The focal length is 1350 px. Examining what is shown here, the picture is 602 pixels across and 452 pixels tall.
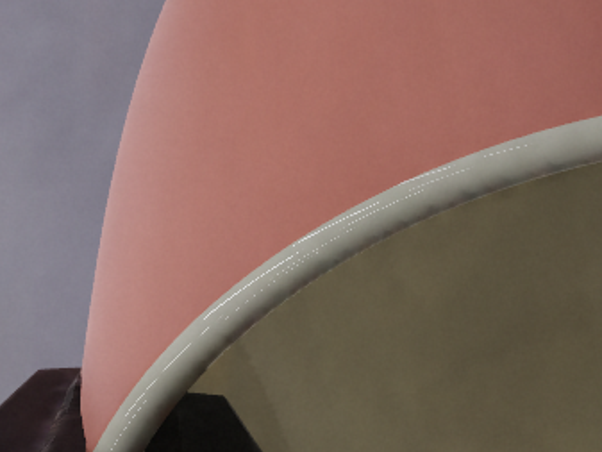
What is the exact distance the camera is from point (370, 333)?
0.167 m

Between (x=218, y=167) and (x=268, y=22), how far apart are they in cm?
1.5

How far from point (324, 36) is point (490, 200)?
9.9 centimetres

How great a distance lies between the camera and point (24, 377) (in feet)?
2.009

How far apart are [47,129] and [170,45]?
496mm

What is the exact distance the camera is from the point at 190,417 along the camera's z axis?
0.318 feet

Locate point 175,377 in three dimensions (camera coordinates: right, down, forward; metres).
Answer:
(-0.007, 0.009, 0.076)

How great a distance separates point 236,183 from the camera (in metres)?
0.082

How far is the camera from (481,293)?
17.5 cm

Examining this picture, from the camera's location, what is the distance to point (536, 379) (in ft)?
0.541

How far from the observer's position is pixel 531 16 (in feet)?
0.259

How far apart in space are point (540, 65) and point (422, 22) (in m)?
0.011

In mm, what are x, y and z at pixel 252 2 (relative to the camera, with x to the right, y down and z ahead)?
(-4, -17, 100)

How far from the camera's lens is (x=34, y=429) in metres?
0.086

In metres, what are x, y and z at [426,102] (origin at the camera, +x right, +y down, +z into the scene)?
(0.007, -0.007, 0.075)

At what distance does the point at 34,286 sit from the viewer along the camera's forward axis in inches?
23.89
